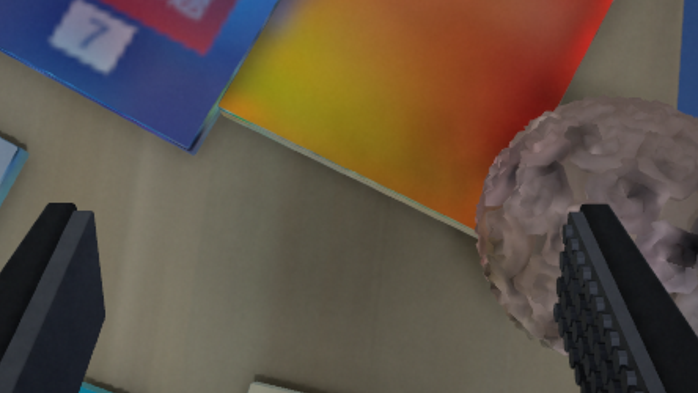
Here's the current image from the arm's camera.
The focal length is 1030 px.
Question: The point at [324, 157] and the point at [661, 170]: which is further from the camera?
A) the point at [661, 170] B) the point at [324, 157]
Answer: B

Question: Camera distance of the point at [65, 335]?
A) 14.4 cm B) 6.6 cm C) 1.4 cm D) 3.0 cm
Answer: A

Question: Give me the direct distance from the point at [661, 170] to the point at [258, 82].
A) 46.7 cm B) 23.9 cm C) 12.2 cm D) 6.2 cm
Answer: B

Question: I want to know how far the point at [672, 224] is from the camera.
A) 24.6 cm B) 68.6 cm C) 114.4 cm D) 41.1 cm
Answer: D

